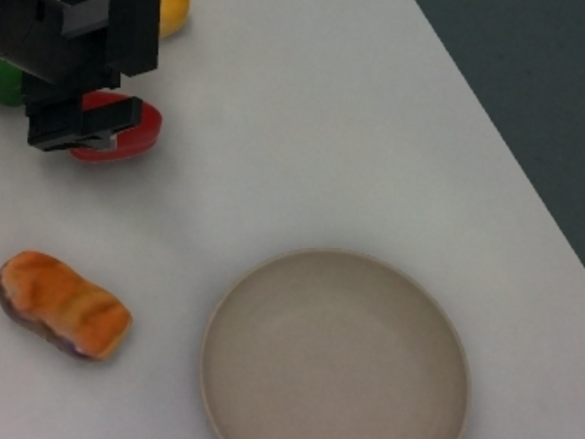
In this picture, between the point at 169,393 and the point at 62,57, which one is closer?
the point at 62,57

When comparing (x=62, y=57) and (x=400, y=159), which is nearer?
(x=62, y=57)

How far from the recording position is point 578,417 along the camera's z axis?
99.0 cm

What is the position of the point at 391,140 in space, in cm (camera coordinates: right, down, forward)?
(9.3, -7.4, 109.9)

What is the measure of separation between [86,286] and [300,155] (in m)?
0.249

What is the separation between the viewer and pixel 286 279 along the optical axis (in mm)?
993

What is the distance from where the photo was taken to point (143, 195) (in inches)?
40.24

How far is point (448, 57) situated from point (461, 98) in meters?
0.050

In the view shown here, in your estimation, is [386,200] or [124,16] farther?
[386,200]

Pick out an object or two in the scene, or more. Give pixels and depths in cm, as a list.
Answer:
- orange brown bread loaf [40,293]: 91.6 cm
- beige round plate [344,381]: 96.2 cm

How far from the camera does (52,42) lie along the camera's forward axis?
0.821 m

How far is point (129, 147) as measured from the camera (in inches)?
39.77

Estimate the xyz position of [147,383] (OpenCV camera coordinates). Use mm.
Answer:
(-116, 130, 937)

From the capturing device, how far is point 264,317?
3.208ft

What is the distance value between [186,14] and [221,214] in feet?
0.662

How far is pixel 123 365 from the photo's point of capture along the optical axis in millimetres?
941

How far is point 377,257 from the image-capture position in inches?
40.65

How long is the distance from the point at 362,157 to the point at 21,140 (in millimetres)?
308
